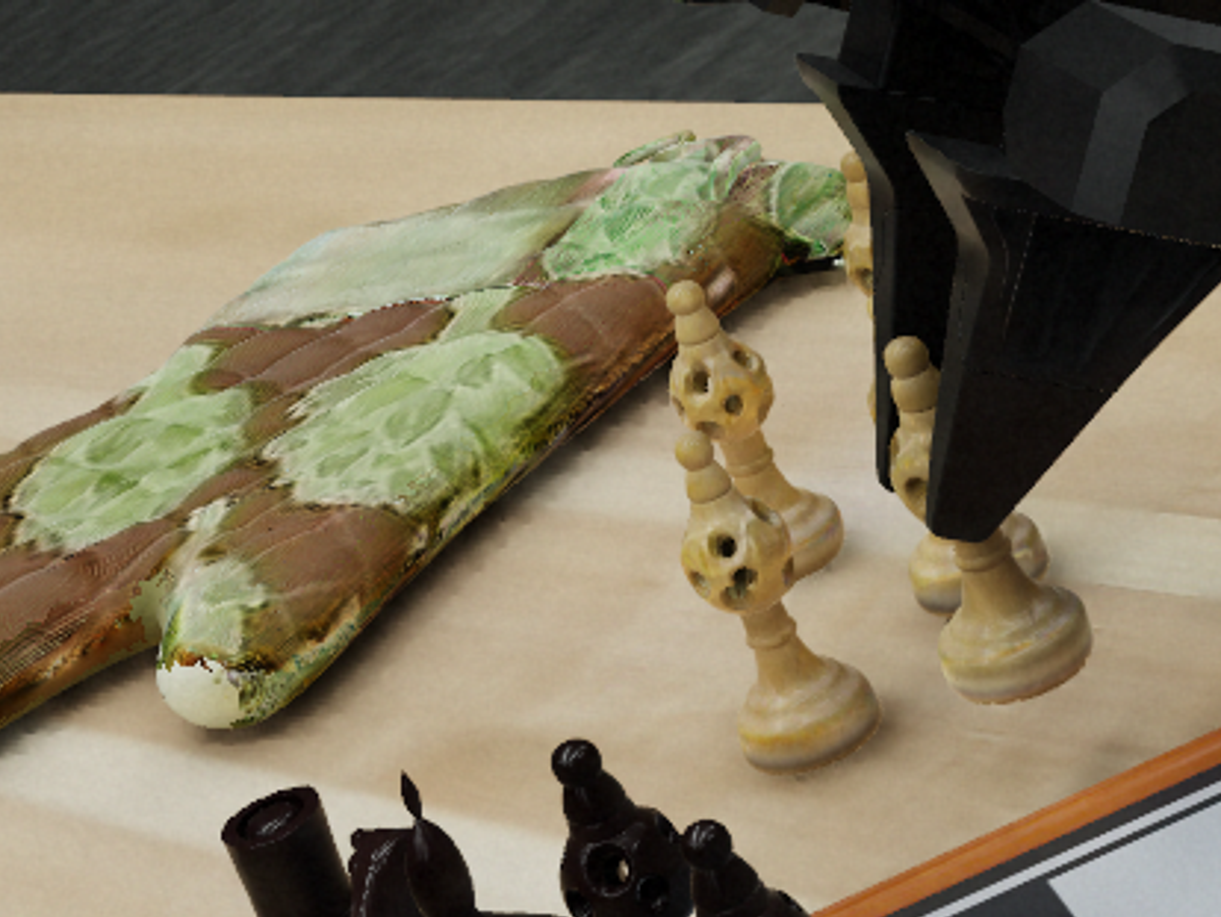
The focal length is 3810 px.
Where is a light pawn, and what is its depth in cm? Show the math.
Position in the image: (1001, 617)
Edge pixels: (1016, 560), (1016, 701)
Size in the image = 701 − 560 = 141 px
Actual size ≈ 2.5 cm
Distance = focal length × actual size / size in the image = 3810 × 2.5 / 141 = 67.6 cm
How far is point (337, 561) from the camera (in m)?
0.85
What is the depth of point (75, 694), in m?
0.89
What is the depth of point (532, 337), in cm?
91.2
